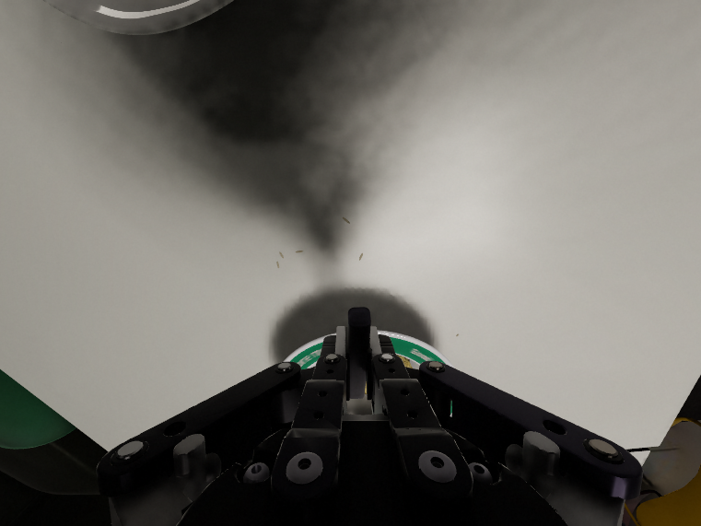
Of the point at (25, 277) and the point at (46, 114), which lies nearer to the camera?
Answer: the point at (46, 114)
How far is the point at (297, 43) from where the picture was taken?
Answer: 153 millimetres
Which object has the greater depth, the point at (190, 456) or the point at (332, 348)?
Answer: the point at (332, 348)
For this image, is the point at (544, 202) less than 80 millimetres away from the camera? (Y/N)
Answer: N
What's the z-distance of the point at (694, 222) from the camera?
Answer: 199 millimetres
